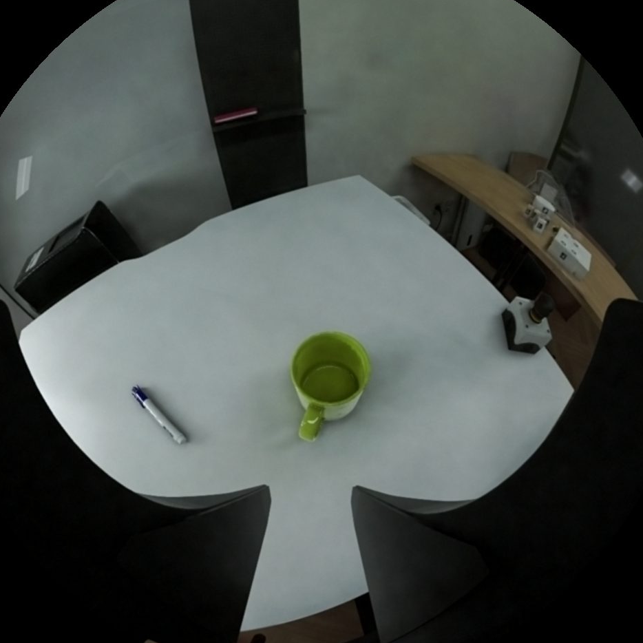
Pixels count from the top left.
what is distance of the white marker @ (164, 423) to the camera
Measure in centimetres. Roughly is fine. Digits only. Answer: 30
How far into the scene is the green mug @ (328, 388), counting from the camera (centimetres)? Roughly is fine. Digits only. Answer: 35
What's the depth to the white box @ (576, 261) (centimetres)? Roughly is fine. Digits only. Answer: 52
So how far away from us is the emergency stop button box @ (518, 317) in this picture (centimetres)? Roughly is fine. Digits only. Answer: 36
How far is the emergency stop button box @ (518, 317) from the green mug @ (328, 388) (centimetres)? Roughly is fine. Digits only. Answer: 35
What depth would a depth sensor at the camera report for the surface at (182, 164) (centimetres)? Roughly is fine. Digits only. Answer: 65
